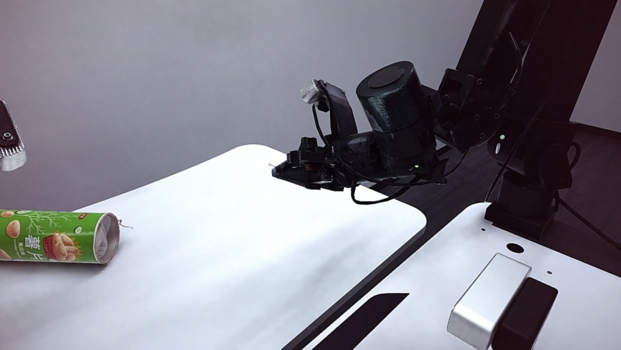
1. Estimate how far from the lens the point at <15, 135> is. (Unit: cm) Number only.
36.4
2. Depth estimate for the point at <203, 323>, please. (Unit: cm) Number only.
46.2
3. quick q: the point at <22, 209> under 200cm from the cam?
yes
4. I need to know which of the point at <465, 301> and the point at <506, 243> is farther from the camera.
point at <506, 243>
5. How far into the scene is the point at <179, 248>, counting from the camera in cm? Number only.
58.4
